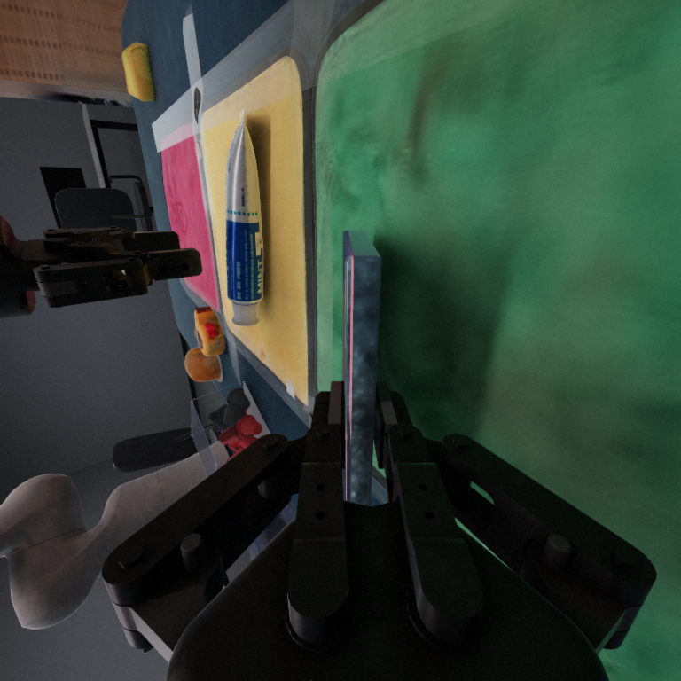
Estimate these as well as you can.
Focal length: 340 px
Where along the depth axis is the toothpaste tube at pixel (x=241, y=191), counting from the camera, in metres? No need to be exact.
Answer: ~0.30 metres.
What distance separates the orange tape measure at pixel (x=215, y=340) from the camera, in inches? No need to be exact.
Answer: ~22 inches.
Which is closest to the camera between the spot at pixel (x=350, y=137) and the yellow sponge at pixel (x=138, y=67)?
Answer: The spot at pixel (x=350, y=137).
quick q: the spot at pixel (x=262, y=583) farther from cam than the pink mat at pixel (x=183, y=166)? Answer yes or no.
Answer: No.
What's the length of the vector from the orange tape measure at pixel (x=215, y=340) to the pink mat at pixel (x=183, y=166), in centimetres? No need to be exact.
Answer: ~28 centimetres.
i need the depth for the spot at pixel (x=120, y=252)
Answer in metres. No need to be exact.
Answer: ~0.25 metres.
